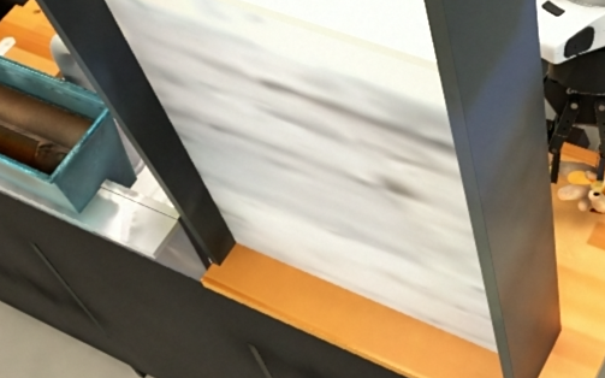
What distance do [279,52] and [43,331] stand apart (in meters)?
1.18

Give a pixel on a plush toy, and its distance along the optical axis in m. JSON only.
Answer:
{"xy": [587, 192], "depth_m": 0.982}

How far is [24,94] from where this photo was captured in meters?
1.05

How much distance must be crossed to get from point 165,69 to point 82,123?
210mm

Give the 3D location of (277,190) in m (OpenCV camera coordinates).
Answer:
(-0.021, 0.002, 0.908)

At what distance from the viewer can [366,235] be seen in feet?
2.90

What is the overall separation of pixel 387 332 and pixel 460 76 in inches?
19.99

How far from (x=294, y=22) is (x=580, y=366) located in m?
0.49

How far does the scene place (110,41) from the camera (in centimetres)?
80.6

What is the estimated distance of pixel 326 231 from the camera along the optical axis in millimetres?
924

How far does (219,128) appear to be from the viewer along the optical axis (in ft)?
2.84

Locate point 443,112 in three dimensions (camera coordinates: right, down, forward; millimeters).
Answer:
(90, -49, 657)

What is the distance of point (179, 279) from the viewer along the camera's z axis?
1.14 meters

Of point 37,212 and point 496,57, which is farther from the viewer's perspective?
point 37,212

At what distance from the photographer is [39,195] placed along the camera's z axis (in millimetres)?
1041

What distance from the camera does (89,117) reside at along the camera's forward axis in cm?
102.9
